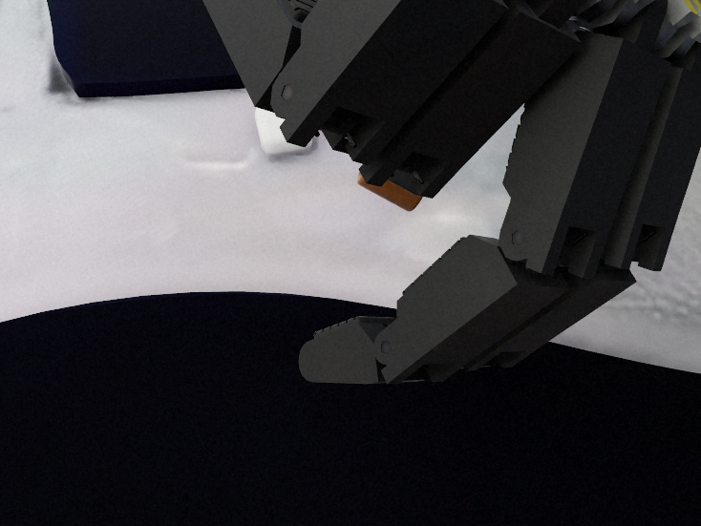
Say the depth of pixel (140, 20).

0.524 m

Taking depth into account, what's the distance between pixel (287, 90) and pixel (553, 367)?

0.191 m

Depth check: which is nearer the camera, pixel (159, 67) or pixel (435, 171)?

pixel (435, 171)

Next: pixel (543, 266) or pixel (392, 336), which is closer to the camera?

pixel (543, 266)

